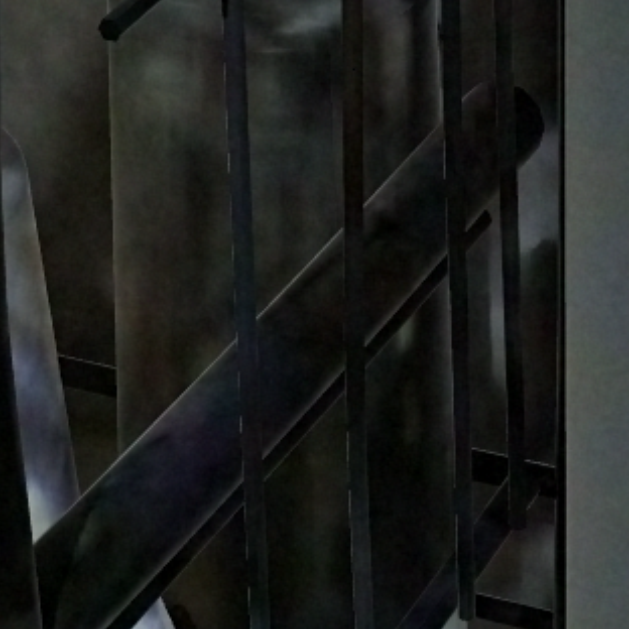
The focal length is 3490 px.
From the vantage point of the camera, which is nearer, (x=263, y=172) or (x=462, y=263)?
(x=462, y=263)

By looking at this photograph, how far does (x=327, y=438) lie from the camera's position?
0.567 meters

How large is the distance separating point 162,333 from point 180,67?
0.161 feet

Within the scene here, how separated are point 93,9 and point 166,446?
0.655ft

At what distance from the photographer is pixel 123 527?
436 millimetres

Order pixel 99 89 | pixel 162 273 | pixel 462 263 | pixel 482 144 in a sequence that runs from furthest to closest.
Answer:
pixel 99 89
pixel 162 273
pixel 482 144
pixel 462 263

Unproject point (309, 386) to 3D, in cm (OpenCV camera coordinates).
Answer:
(-0.1, 1.0, 47.3)

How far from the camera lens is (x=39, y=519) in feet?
1.837

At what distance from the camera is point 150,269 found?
1.842ft

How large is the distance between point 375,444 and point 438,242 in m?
0.072

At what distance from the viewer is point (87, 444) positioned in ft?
2.252

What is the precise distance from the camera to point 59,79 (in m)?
0.646

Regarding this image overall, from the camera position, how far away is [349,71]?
429 mm

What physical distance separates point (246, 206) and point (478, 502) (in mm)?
254

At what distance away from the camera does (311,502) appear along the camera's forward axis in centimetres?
57.2

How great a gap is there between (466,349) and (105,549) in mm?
75

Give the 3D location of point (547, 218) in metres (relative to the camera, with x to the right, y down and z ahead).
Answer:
(0.041, -0.017, 0.615)

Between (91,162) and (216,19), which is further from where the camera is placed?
(91,162)

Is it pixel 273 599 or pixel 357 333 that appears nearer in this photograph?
pixel 357 333

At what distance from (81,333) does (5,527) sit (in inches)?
10.70

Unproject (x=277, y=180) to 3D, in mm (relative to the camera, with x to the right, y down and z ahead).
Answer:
(-6, -21, 543)

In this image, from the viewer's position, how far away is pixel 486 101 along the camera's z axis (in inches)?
20.93

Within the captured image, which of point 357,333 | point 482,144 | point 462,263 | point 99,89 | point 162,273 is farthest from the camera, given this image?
point 99,89
